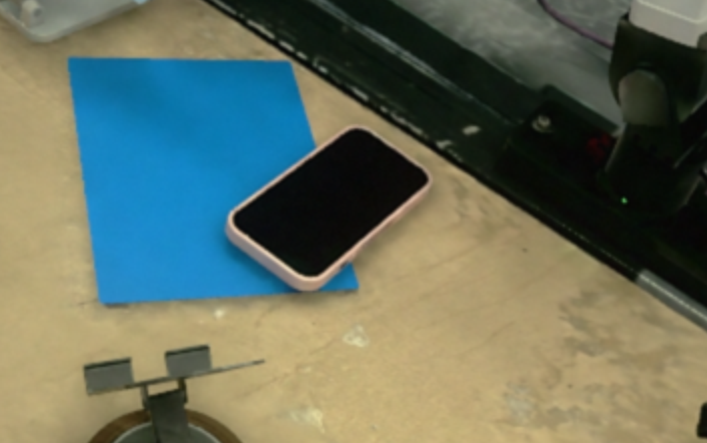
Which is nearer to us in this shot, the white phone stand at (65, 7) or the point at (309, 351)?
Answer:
point at (309, 351)
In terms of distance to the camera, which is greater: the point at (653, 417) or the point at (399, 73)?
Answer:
point at (399, 73)
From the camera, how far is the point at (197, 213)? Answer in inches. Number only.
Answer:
31.8
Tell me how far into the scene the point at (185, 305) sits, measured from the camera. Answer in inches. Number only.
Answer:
29.8
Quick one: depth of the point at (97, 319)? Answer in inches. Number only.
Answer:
29.0
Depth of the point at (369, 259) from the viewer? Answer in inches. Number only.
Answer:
32.0
